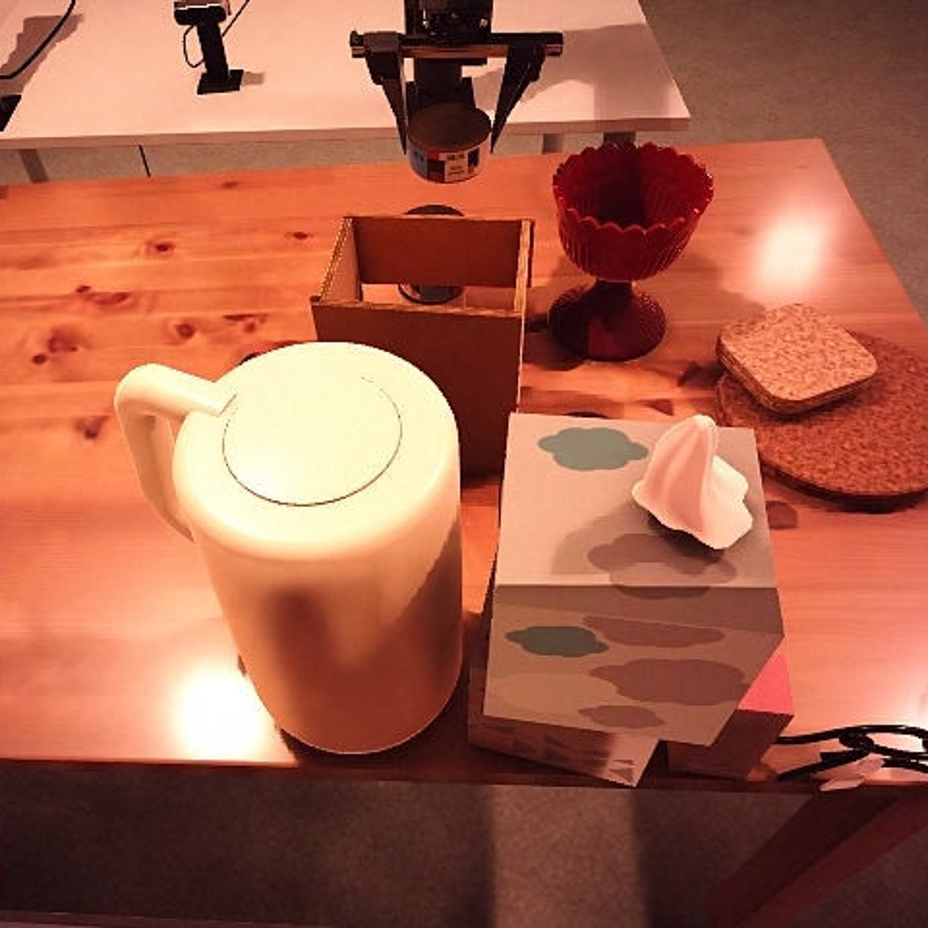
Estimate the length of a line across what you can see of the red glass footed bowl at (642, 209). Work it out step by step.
Physical span ≈ 19.2 cm
Edges: (627, 361), (633, 141)
Apparent span = √((633 - 627)² + (361 - 141)²) = 220 px
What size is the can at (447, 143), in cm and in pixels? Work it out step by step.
Physical span ≈ 6.4 cm
Edges: (407, 143), (488, 143)
Apparent span = 488 - 407 = 81 px
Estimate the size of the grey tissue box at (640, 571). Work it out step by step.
Physical span ≈ 16.2 cm
Edges: (629, 734), (651, 421)
Apparent span = √((651 - 629)² + (734 - 421)²) = 314 px
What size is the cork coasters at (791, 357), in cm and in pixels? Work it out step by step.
Physical span ≈ 10.2 cm
Edges: (736, 377), (852, 337)
Apparent span = √((852 - 736)² + (377 - 337)²) = 123 px
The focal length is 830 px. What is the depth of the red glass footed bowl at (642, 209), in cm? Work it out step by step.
Depth = focal length × physical span / apparent span = 830 × 19.2 / 220 = 72.4 cm
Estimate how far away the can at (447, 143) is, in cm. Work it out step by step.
Depth = focal length × physical span / apparent span = 830 × 6.4 / 81 = 65.6 cm
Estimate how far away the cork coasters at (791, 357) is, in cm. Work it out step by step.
Depth = focal length × physical span / apparent span = 830 × 10.2 / 123 = 68.8 cm
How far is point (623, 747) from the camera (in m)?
0.498
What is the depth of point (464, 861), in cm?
120.6
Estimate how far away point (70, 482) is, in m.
0.754
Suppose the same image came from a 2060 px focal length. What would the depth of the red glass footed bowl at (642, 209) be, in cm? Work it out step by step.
Depth = focal length × physical span / apparent span = 2060 × 19.2 / 220 = 179.8 cm
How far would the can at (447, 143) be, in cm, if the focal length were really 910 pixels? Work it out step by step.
Depth = focal length × physical span / apparent span = 910 × 6.4 / 81 = 71.9 cm
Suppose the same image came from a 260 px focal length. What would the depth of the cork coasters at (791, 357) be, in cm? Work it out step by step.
Depth = focal length × physical span / apparent span = 260 × 10.2 / 123 = 21.6 cm
